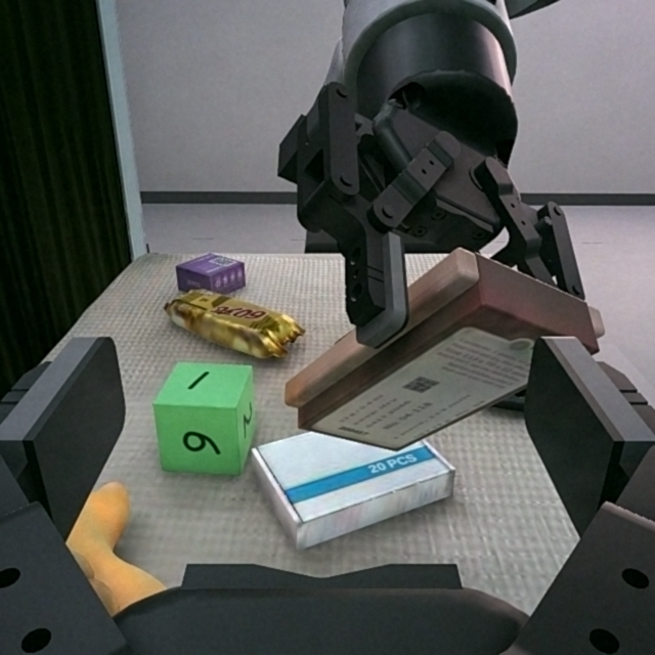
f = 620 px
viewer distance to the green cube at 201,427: 0.482 metres
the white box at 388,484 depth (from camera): 0.454 metres
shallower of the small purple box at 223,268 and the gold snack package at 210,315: the gold snack package
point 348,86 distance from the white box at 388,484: 0.277 metres
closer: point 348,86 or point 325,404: point 325,404
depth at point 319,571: 0.414 metres
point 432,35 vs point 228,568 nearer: point 228,568
